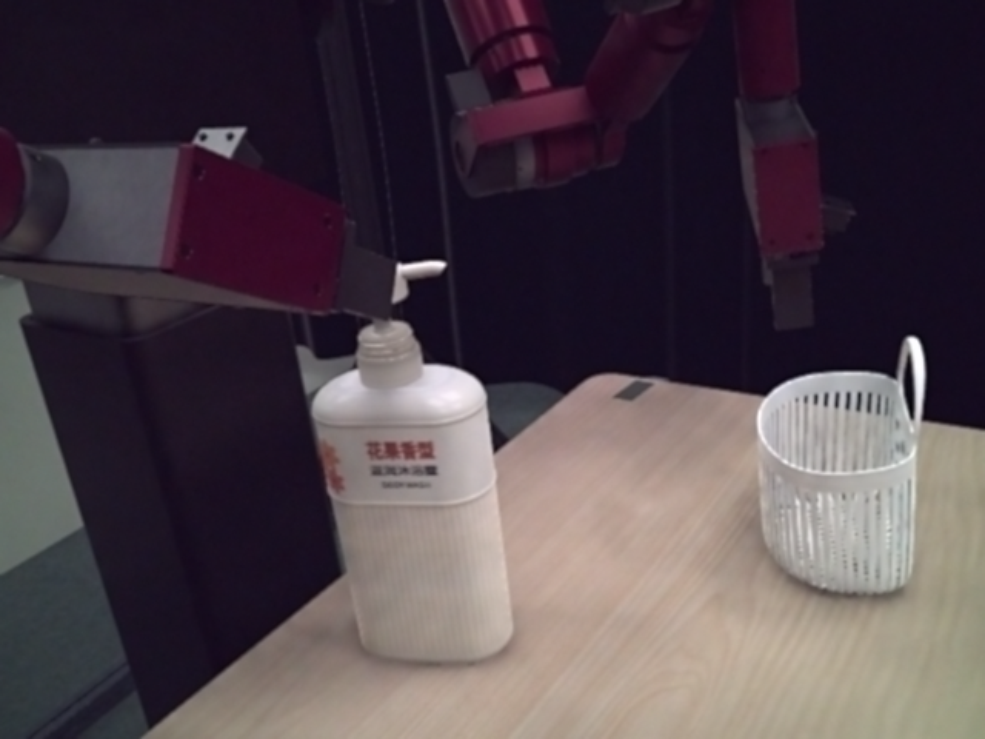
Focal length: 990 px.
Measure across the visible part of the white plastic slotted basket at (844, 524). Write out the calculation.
Physical span ~ 9.1 cm
Edge pixels: (759, 457), (915, 467)
Apparent span = sqrt((915 - 759)**2 + (467 - 457)**2) = 156 px
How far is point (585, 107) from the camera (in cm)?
88.1
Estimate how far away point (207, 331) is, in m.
0.79
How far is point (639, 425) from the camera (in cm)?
86.3
